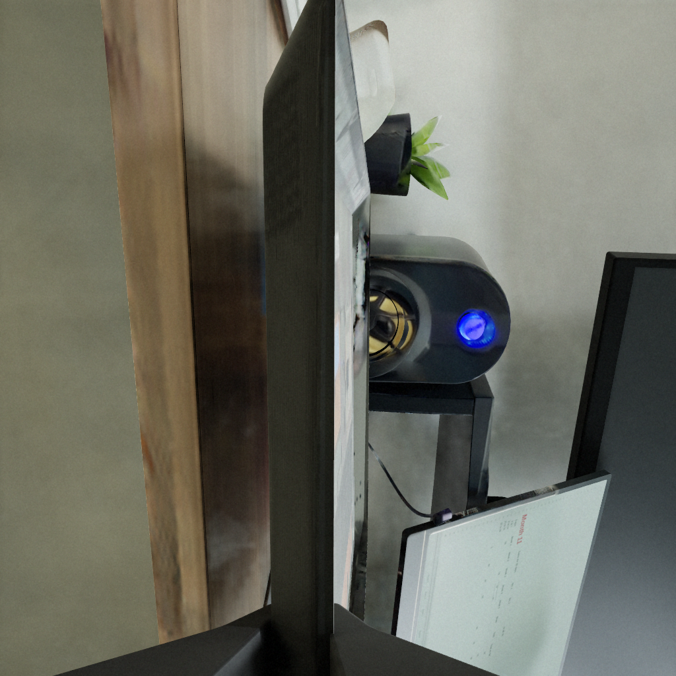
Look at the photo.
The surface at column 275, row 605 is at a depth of 118 millimetres.
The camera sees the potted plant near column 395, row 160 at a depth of 660 millimetres.
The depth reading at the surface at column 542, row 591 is 742 millimetres.
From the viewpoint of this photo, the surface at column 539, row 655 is 790 millimetres away.
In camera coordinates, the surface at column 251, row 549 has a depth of 322 millimetres.
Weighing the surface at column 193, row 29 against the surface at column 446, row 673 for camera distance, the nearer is the surface at column 446, row 673.
